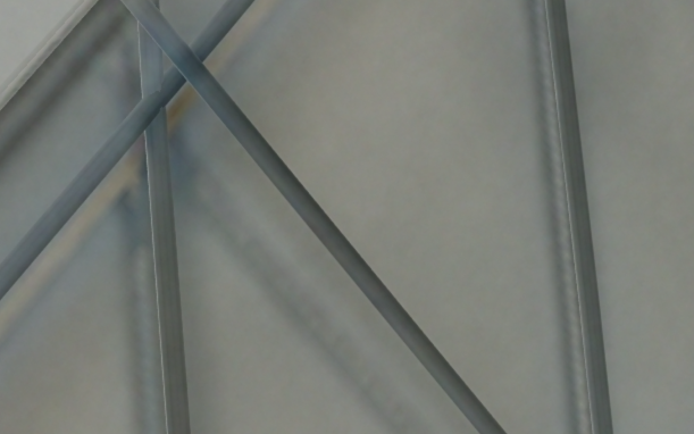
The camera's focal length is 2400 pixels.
estimated depth of point (x=521, y=326) (millimeters) ... 373
depth to point (x=446, y=405) (millimeters) ... 361
range point (x=99, y=1) to point (x=420, y=236) (millimeters) ... 64
estimated 3D distance, point (x=521, y=326) to point (x=417, y=328) (millimeters) ... 34
sensor-to-point (x=417, y=328) distance (millimeters) ... 344
